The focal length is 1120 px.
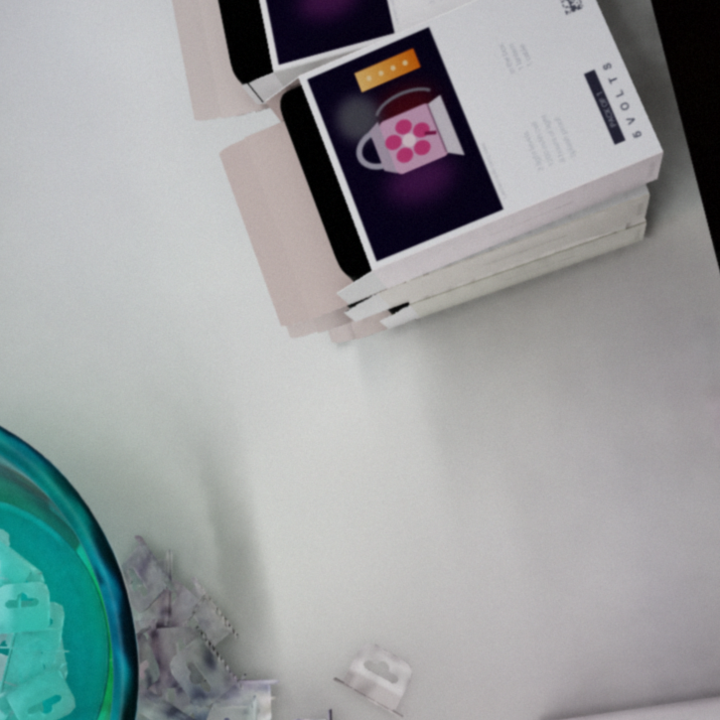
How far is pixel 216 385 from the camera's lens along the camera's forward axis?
0.805m

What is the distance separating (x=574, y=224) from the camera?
62.5 centimetres

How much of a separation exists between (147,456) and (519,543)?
0.271 metres

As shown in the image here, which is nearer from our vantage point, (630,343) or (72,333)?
(630,343)

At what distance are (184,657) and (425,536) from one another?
181 millimetres

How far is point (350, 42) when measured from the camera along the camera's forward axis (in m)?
0.658

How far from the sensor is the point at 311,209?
649mm

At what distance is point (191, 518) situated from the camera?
79.6cm

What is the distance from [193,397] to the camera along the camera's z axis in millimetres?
807

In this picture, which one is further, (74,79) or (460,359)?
(74,79)

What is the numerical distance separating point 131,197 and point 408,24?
28.0 cm

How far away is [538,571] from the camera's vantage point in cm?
74.5

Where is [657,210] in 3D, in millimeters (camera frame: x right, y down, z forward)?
(204, -103, 759)

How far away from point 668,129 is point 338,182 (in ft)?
0.937

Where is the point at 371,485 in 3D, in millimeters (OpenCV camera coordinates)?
(8, 86, 774)

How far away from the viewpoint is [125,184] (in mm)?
838

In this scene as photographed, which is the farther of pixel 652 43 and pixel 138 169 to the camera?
pixel 138 169

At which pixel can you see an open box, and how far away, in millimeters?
(609, 218), 637 millimeters
